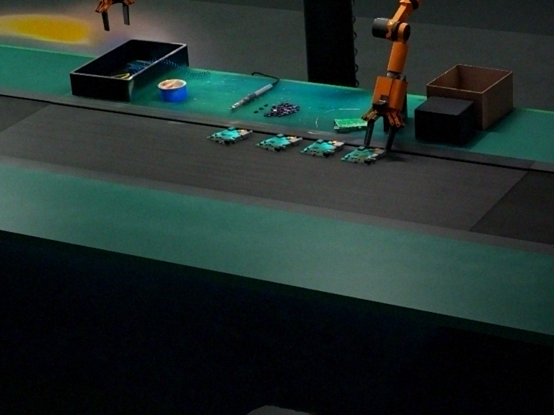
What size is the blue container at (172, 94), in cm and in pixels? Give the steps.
Physical size ≈ 8.1 cm
Opposite edges: (160, 92), (186, 89)
Size in pixels = sqrt((186 - 160)^2 + (92 - 89)^2) = 26 px
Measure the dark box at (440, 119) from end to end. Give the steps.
Physical size ≈ 17.9 cm
Opposite edges: (414, 116), (475, 124)
Size in pixels = sqrt((475 - 414)^2 + (124 - 116)^2) = 62 px
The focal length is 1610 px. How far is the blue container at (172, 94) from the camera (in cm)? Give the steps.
Distance from the camera = focal length * physical size / size in pixels = 1610 * 8.1 / 26 = 501.6 cm
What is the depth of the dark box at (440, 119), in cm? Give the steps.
Distance from the camera = focal length * physical size / size in pixels = 1610 * 17.9 / 62 = 464.8 cm
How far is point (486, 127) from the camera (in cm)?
462.2
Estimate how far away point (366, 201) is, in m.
4.219
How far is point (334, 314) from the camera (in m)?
5.052
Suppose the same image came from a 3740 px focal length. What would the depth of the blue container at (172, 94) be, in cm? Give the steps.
Distance from the camera = focal length * physical size / size in pixels = 3740 * 8.1 / 26 = 1165.2 cm
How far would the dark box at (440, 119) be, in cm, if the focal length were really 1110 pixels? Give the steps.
Distance from the camera = focal length * physical size / size in pixels = 1110 * 17.9 / 62 = 320.5 cm
